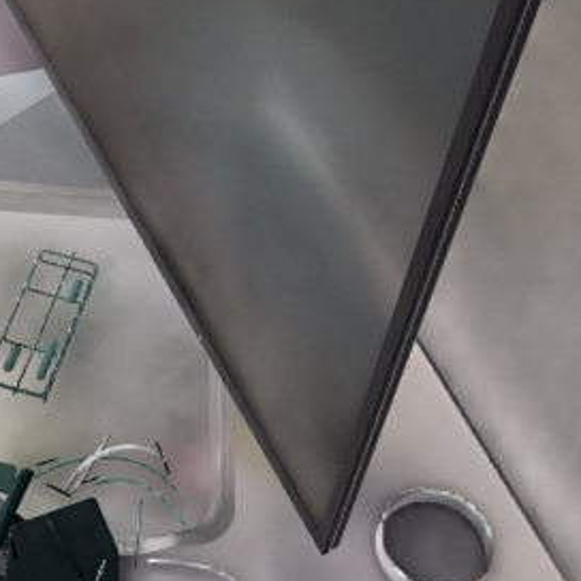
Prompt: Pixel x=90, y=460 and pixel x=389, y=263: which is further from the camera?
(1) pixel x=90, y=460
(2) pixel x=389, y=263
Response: (1)

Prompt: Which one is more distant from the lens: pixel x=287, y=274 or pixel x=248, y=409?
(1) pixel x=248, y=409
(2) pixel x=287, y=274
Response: (1)

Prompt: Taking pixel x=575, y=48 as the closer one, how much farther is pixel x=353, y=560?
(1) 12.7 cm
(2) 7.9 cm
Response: (1)

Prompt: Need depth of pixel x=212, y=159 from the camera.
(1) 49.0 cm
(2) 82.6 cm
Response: (2)

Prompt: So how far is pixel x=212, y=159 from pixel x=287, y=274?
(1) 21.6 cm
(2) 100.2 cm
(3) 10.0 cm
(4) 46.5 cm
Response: (3)

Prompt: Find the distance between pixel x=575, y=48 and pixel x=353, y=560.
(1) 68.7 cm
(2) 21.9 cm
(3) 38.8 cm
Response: (3)

